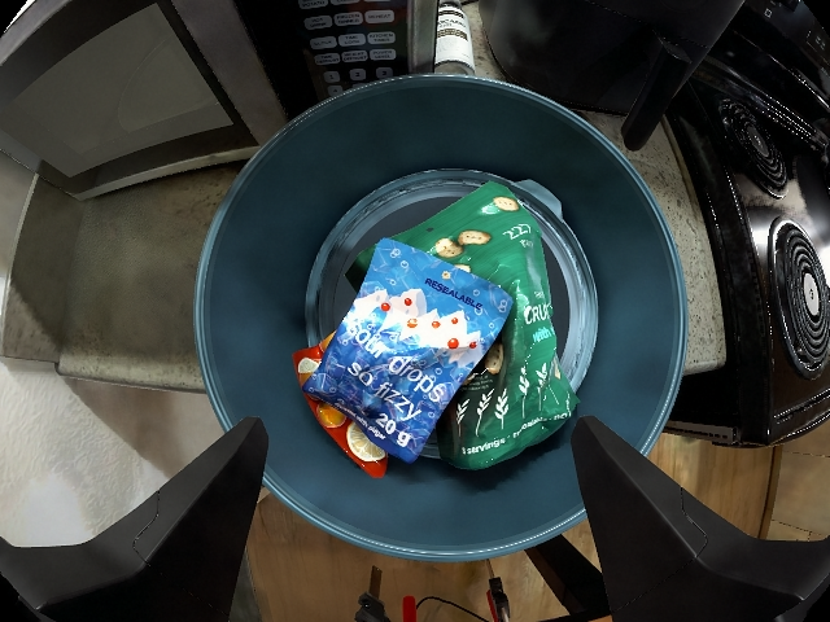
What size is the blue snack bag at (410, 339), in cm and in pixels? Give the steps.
Physical size ~ 11.2 cm
Opposite edges: (362, 431), (451, 264)
Size in the image = sqrt((451 - 362)**2 + (431 - 264)**2) = 189 px
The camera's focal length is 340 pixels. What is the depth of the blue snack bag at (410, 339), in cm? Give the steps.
Depth = focal length * physical size / size in the image = 340 * 11.2 / 189 = 20.1 cm
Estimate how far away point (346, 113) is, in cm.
20.3
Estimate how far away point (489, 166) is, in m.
0.257
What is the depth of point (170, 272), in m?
0.300
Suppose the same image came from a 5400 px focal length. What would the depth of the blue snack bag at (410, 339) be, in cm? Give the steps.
Depth = focal length * physical size / size in the image = 5400 * 11.2 / 189 = 320.0 cm
